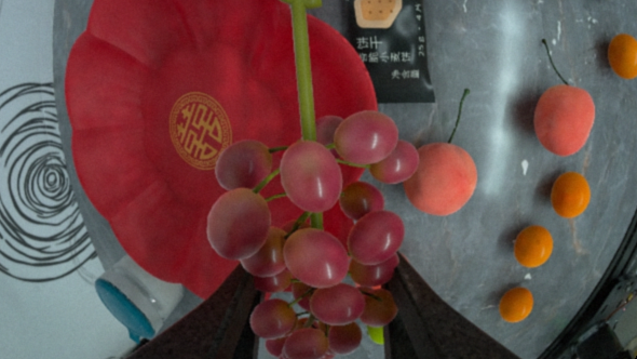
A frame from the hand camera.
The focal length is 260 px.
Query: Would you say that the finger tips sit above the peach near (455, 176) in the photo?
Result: no
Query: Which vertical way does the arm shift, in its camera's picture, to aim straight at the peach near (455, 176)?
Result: up
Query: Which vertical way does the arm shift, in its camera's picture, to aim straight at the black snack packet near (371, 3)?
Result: up
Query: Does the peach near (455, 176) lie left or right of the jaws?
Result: right
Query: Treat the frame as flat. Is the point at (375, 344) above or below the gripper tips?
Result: below
